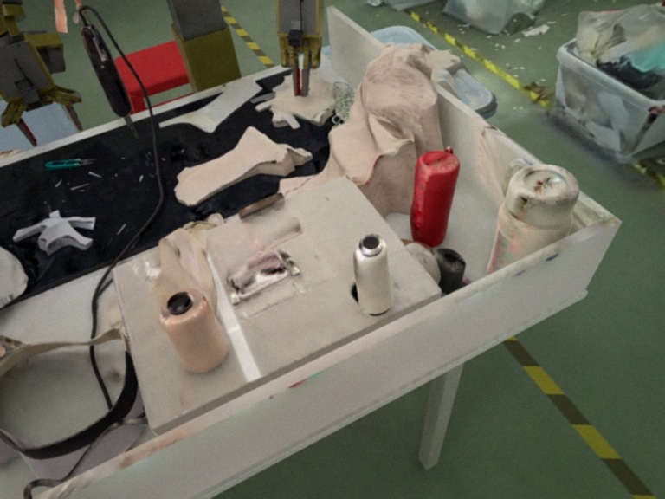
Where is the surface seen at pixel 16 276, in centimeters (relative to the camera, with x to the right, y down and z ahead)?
(-53.9, 4.6, 83.6)

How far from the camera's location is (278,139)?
106.8 cm

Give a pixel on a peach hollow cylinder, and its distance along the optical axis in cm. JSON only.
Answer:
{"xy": [180, 310], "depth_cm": 53.0}

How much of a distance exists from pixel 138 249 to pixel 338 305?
17.30 inches

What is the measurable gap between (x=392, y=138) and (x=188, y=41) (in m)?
0.793

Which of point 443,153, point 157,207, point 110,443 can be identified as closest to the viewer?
point 110,443

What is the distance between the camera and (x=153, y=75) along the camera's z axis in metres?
1.948

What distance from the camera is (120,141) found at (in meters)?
1.108

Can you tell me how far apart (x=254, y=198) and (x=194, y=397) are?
460 mm

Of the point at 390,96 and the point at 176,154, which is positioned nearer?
the point at 390,96

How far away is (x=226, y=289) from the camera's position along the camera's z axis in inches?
26.68

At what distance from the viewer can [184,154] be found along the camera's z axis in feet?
3.474

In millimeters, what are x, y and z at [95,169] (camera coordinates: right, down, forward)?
(-507, -171, 1050)

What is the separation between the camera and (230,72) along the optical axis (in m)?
1.475

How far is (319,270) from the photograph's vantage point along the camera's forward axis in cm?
68.5

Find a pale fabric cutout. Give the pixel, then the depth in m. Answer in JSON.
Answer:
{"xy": [223, 106], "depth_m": 1.162}

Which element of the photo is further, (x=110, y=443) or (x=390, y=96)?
(x=390, y=96)

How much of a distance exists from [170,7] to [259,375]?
1.183 metres

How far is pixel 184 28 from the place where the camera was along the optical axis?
1.340 metres
